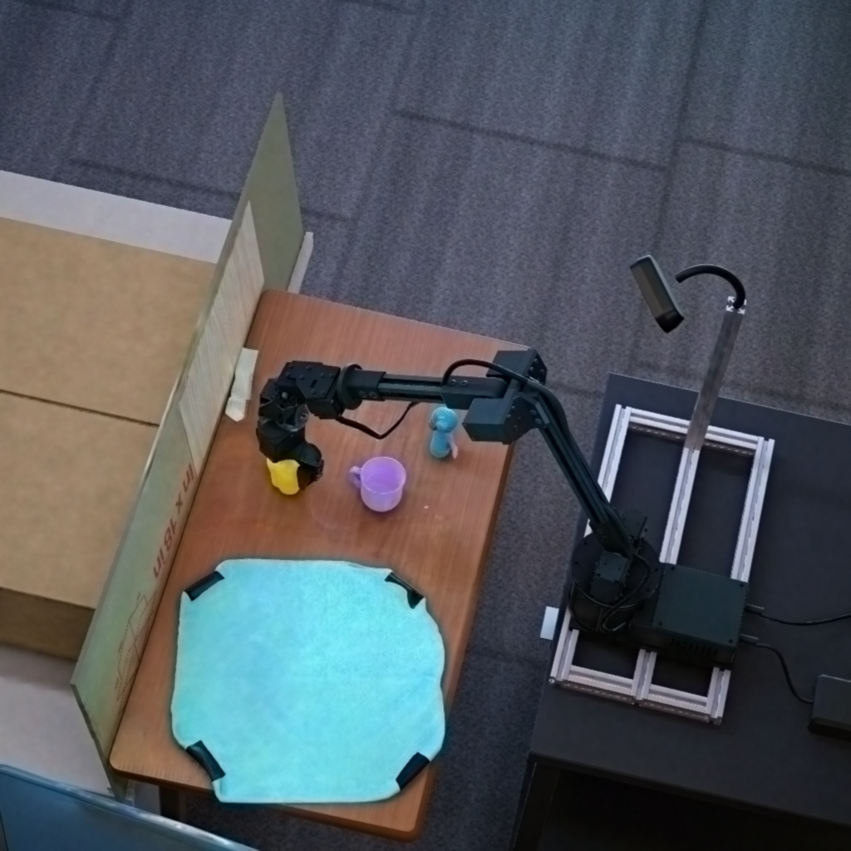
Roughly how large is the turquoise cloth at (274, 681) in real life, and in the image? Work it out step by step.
True size ~ 29.0 cm
Edge pixels: (174, 681), (440, 681)
Size in pixels = 440 - 174 = 266 px
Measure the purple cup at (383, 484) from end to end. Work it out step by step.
True size ~ 6.1 cm
Edge pixels: (368, 461), (397, 505)
Size in pixels = sqrt((397 - 368)**2 + (505 - 461)**2) = 53 px
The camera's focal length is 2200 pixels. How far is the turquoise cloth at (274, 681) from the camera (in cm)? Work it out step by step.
Distance = focal length * true size / size in pixels = 2200 * 29.0 / 266 = 239.8 cm
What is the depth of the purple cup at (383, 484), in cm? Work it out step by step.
Distance = focal length * true size / size in pixels = 2200 * 6.1 / 53 = 253.2 cm
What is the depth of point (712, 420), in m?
2.672
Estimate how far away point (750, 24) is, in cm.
400.4
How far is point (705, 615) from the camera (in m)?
2.437
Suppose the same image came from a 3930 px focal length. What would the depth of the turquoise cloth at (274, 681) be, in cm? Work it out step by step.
Distance = focal length * true size / size in pixels = 3930 * 29.0 / 266 = 428.5 cm
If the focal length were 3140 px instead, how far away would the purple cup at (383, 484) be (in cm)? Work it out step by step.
Distance = focal length * true size / size in pixels = 3140 * 6.1 / 53 = 361.4 cm
